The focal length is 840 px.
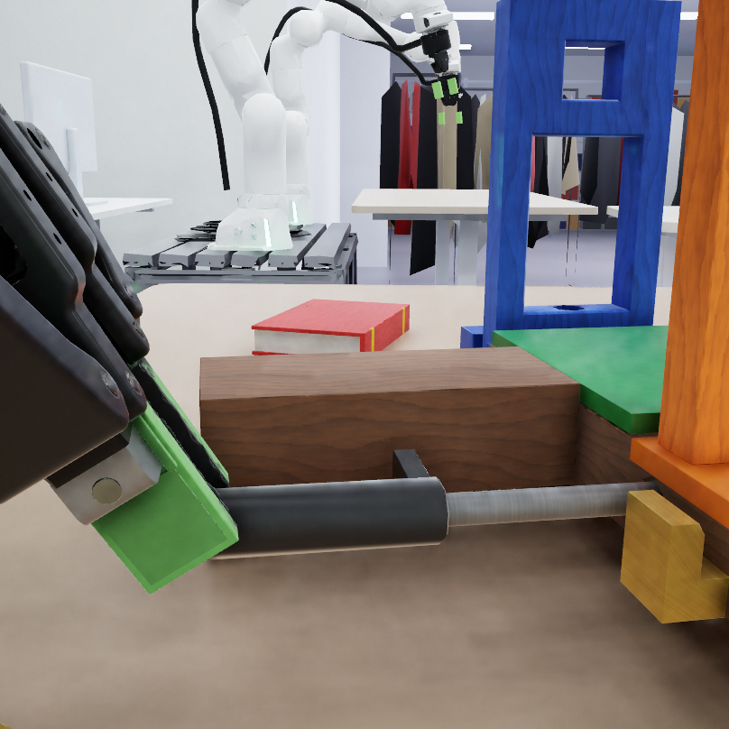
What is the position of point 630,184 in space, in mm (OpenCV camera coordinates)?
(107, -72, 339)

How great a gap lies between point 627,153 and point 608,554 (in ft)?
0.562

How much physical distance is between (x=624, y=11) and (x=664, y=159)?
0.058 metres

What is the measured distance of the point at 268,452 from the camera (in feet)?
0.782

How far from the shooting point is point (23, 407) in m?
0.127

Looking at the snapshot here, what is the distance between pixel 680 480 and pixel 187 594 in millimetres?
129

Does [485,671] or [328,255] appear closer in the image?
[485,671]

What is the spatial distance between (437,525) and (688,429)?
0.213 feet

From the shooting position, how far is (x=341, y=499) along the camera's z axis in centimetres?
19.4

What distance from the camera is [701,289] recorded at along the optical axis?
0.195 meters

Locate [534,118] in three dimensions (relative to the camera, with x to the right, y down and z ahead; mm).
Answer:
(64, -93, 319)

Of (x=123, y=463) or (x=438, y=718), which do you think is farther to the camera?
(x=438, y=718)

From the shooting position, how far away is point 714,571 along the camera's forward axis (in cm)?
18.4

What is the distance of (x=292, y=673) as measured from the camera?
0.191 m

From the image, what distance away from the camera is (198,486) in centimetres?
17.3

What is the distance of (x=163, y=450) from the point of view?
16.7 centimetres

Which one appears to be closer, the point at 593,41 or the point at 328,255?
the point at 593,41

